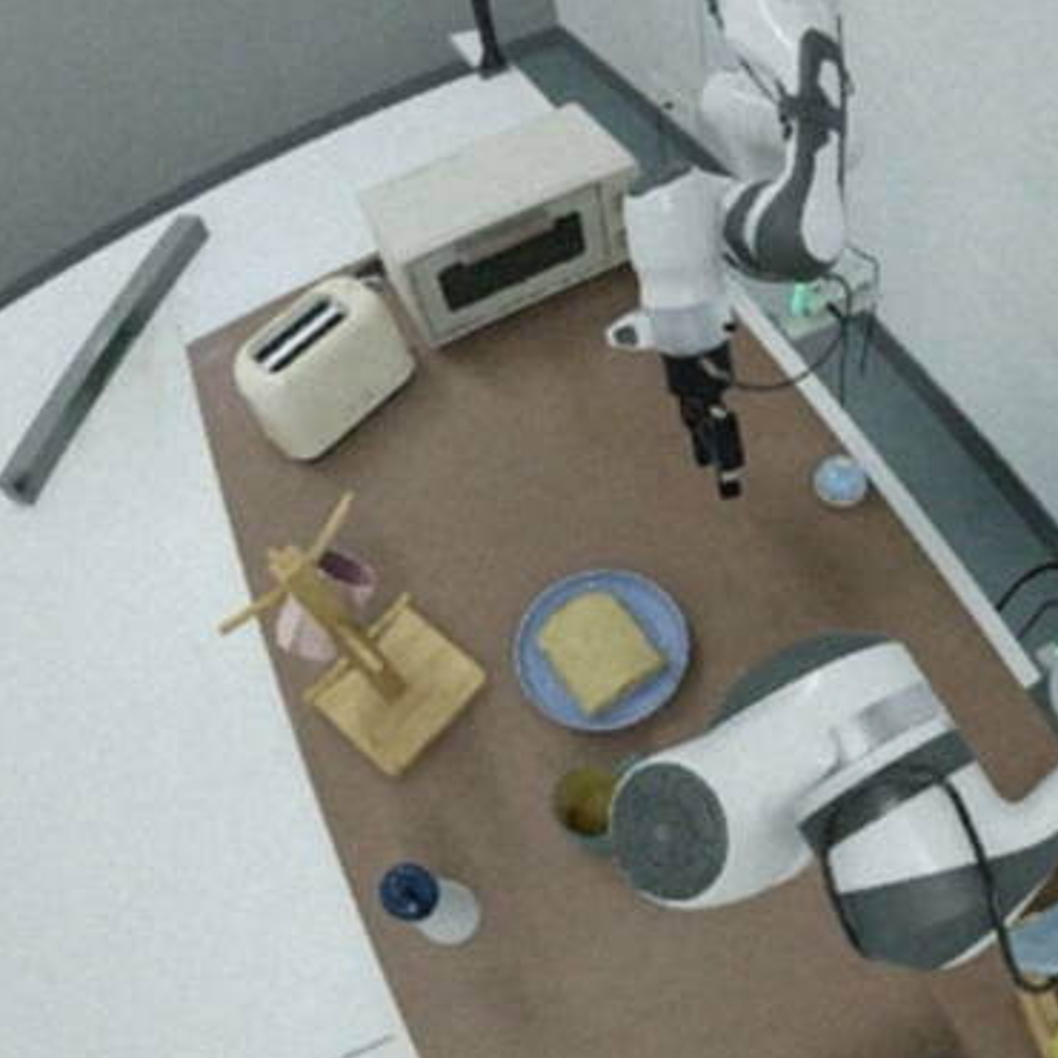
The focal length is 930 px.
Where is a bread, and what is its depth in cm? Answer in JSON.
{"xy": [610, 633], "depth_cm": 107.3}
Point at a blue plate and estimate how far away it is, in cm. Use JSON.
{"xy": [550, 696], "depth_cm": 106.3}
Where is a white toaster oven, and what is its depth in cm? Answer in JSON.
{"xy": [530, 244], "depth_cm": 124.5}
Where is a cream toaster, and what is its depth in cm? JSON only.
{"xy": [290, 376], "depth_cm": 114.4}
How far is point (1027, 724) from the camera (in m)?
0.994
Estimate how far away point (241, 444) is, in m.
1.303
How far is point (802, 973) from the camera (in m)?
0.901
